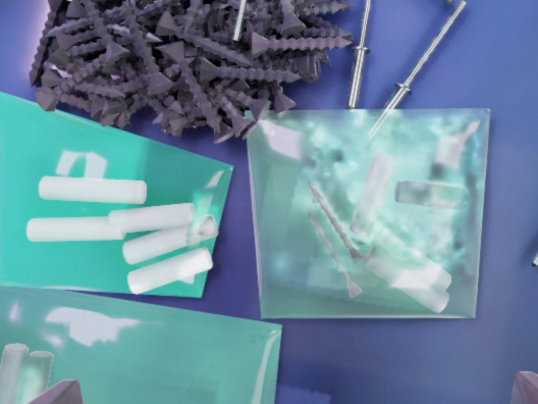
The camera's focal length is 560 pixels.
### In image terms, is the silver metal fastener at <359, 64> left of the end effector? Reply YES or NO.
NO

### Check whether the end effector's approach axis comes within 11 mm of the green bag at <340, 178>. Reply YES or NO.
NO

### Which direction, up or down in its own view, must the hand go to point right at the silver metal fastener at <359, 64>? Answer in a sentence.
For the jaws to point directly at the silver metal fastener at <359, 64>, the camera frame direction is up.

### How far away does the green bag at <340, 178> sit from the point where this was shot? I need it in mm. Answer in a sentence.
The camera sees the green bag at <340, 178> at a depth of 149 mm.

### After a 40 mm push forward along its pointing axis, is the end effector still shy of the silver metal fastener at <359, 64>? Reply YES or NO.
YES

